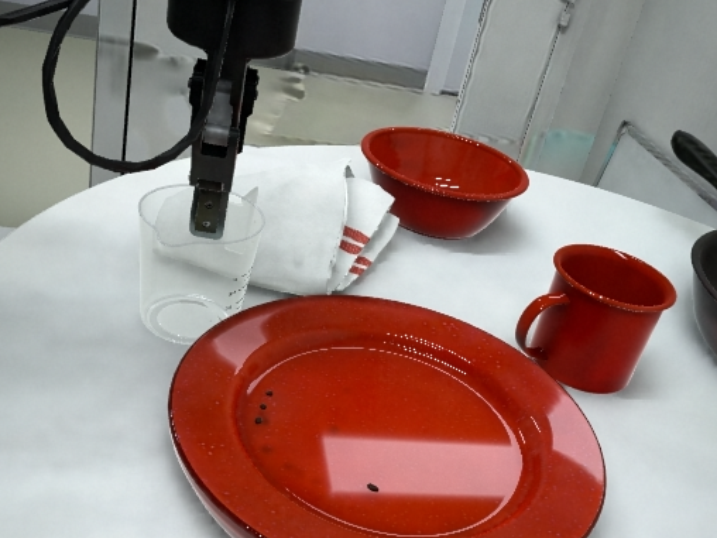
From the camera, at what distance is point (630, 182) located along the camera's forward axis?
179.1 centimetres

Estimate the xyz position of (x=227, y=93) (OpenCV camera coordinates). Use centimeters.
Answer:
(-7.3, -9.8, 47.0)

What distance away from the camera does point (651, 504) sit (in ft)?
1.71

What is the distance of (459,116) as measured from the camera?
190.1 centimetres

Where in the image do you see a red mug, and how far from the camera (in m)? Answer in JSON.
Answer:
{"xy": [616, 328], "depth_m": 0.586}

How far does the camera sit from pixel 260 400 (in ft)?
1.66

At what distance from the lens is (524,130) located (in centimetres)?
194.5

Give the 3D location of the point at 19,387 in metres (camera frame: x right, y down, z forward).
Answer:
(-0.202, 0.071, 0.495)

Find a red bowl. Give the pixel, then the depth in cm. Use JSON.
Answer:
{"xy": [460, 180], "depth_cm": 87.2}

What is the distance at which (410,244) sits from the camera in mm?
768

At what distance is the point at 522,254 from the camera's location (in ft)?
2.62

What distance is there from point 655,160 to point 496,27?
0.44 metres

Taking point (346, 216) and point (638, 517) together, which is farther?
point (346, 216)

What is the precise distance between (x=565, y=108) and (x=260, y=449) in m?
1.64

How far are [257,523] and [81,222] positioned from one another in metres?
0.36

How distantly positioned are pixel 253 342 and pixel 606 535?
0.25m

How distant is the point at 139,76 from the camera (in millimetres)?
1741

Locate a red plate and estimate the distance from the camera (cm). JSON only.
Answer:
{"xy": [295, 453], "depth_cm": 47.2}

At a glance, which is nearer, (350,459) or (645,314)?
(350,459)

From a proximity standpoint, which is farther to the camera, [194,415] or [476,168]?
[476,168]
